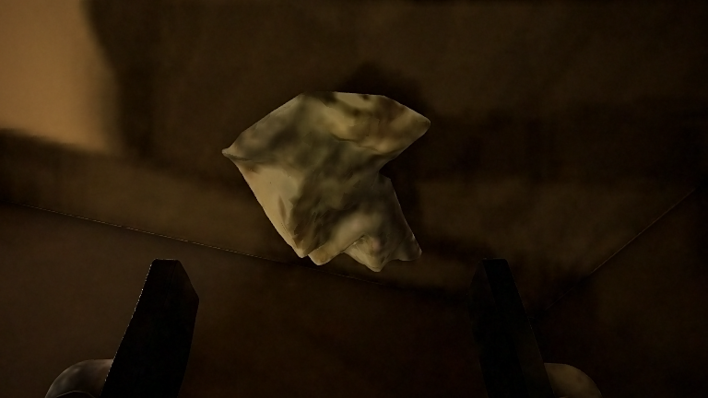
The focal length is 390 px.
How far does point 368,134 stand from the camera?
120 millimetres

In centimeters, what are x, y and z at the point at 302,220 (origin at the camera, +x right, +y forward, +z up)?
(-1.7, 13.2, -0.7)

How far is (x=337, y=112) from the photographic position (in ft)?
0.371

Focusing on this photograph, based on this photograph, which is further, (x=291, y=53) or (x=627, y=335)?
(x=627, y=335)

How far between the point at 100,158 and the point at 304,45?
92 millimetres

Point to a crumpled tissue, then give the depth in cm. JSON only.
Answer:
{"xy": [292, 162], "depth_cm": 11.7}

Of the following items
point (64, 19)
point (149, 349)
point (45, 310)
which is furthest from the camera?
point (45, 310)

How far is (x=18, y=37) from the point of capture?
4.66 inches

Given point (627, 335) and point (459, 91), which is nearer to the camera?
point (459, 91)

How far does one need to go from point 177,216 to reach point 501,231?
14.5cm

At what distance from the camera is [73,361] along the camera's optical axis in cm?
13.0

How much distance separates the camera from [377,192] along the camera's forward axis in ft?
0.479

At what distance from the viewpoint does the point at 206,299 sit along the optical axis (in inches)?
6.38

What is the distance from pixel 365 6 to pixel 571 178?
106mm

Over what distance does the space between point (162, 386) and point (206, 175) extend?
8.3 cm

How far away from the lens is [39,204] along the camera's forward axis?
163 mm

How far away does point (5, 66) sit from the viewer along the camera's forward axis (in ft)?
0.408

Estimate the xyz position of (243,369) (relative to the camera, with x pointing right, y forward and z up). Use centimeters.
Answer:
(-4.2, 14.7, -6.5)
